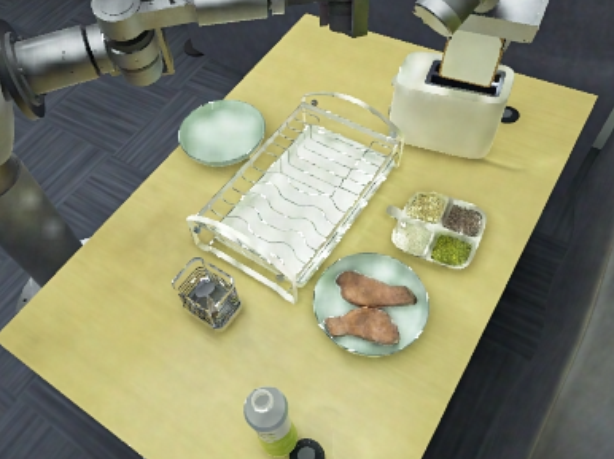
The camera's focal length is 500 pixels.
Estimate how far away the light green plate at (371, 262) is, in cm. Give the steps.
True span ≈ 20.9 cm
Opposite edges: (313, 304), (429, 304)
Apparent span = 429 - 313 = 116 px
Depth = focal length × true span / apparent span = 500 × 20.9 / 116 = 90.1 cm
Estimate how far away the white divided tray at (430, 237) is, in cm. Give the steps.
True span ≈ 18.4 cm
Opposite edges: (386, 211), (478, 242)
Apparent span = √((478 - 386)² + (242 - 211)²) = 97 px
Depth = focal length × true span / apparent span = 500 × 18.4 / 97 = 94.8 cm
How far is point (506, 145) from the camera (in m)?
1.125
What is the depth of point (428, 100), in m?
1.025
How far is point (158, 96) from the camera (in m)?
2.504
